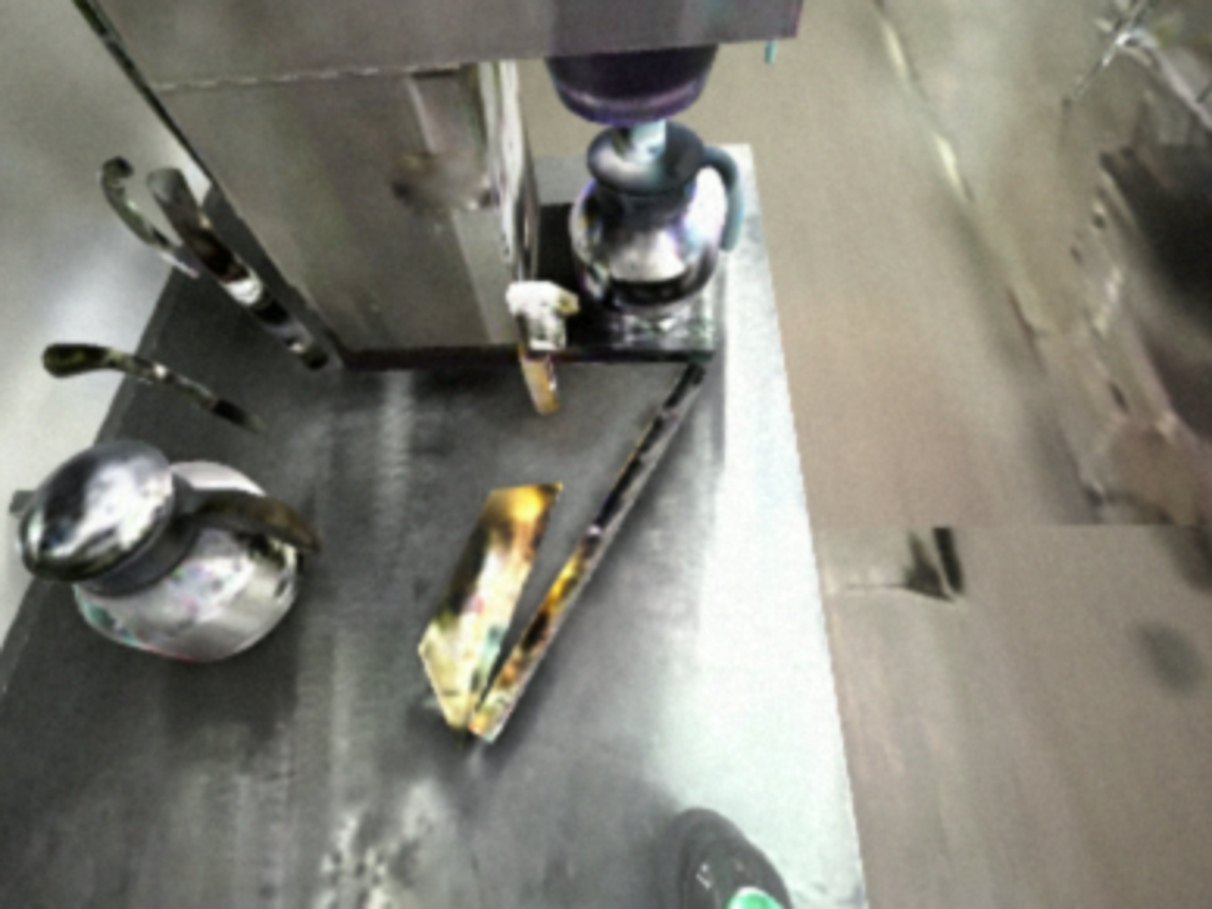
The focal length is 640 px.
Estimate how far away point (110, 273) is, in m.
0.631
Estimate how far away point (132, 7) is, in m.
0.395
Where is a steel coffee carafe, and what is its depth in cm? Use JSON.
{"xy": [170, 573], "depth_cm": 49.7}
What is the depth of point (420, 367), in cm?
72.5
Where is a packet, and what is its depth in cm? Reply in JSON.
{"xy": [507, 532], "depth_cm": 60.2}
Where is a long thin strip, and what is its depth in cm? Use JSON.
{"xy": [670, 417], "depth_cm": 64.4}
